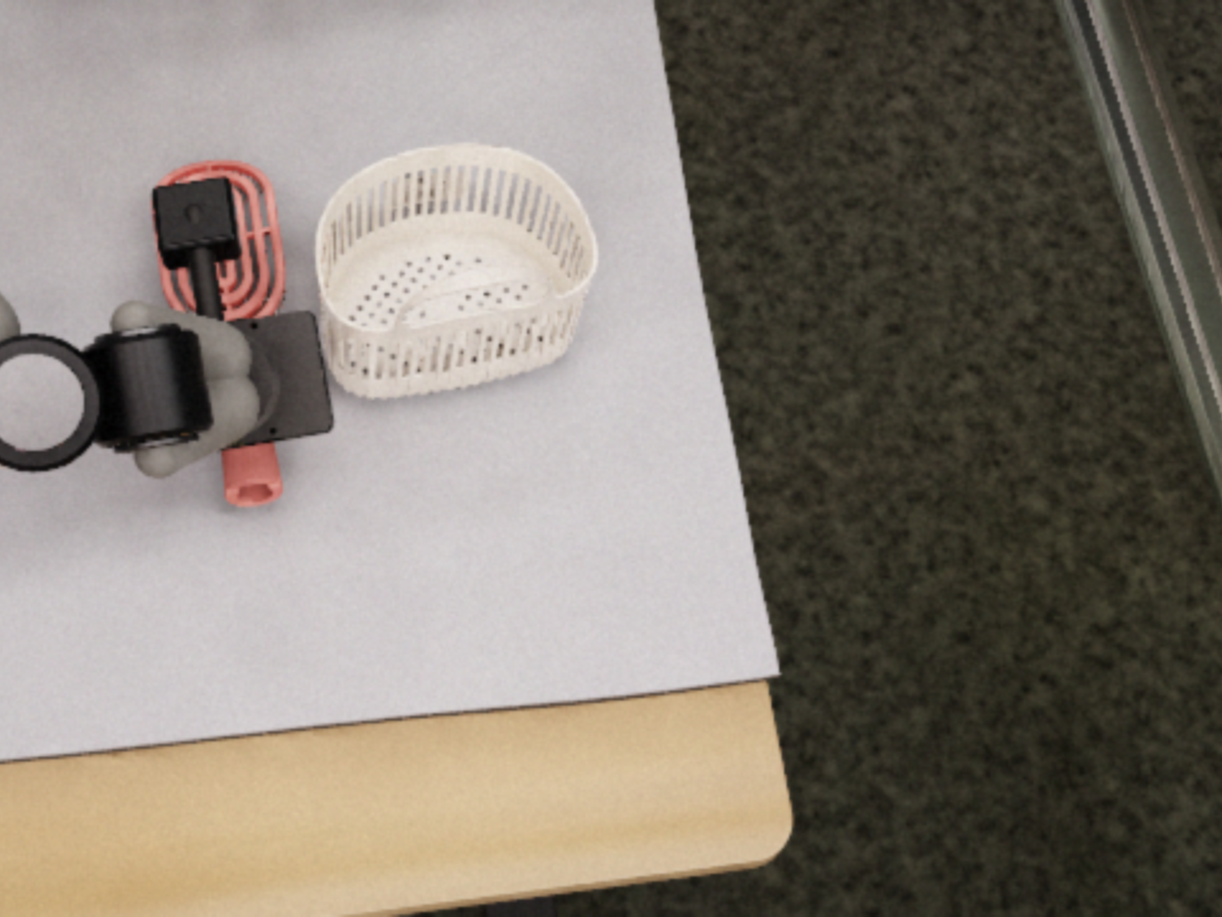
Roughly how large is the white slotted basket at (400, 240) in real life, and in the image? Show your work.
True span ≈ 17.0 cm
Opposite edges: (318, 283), (597, 248)
Span in the image = √((597 - 318)² + (283 - 248)²) = 281 px
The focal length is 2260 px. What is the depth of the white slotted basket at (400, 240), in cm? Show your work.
Distance from the camera = focal length × true span / span in the image = 2260 × 17.0 / 281 = 136.7 cm
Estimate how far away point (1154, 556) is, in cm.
215.2
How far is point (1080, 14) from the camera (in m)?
2.350
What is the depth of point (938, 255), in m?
2.251
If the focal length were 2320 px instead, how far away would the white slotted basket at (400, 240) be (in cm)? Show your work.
Distance from the camera = focal length × true span / span in the image = 2320 × 17.0 / 281 = 140.4 cm
